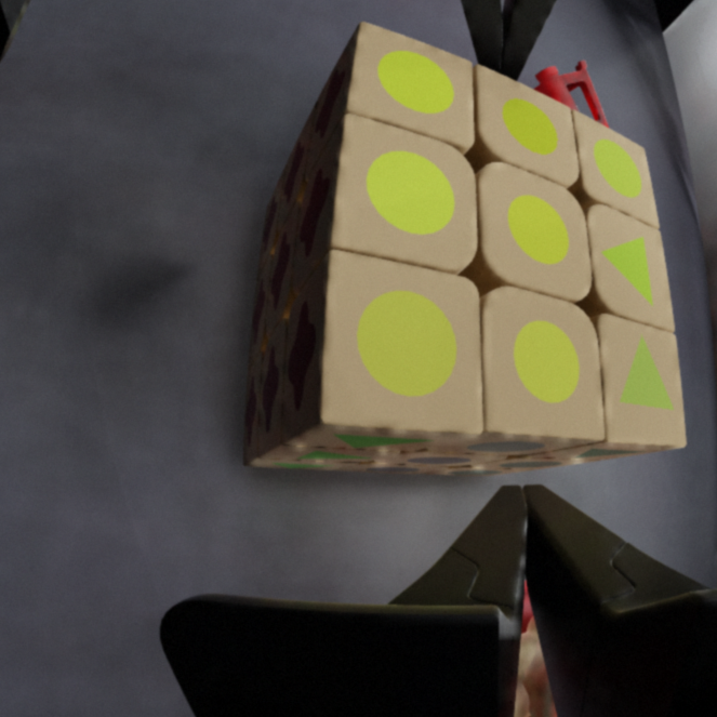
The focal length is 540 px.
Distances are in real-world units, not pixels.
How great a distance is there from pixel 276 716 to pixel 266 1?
0.844 ft

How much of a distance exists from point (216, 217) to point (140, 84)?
0.219 feet

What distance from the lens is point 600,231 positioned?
0.373ft

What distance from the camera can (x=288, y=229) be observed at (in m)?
0.130

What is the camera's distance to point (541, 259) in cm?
10.4

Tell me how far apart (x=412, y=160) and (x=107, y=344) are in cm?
10.8

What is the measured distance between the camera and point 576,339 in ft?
0.334

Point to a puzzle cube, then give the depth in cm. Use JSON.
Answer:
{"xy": [528, 216], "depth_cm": 10.5}

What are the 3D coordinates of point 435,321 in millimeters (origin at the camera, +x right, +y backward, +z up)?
(13, -91, 6)

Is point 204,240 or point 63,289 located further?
point 204,240

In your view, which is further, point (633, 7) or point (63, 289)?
point (633, 7)

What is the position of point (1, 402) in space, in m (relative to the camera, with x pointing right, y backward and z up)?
(-0.108, -0.138, -0.011)

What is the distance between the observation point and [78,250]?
6.17 inches

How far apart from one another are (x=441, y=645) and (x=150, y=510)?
0.433 ft

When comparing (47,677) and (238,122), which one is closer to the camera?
(47,677)

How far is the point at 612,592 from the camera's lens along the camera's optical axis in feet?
0.177

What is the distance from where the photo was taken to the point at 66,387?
0.480ft

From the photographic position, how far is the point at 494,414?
0.296 ft
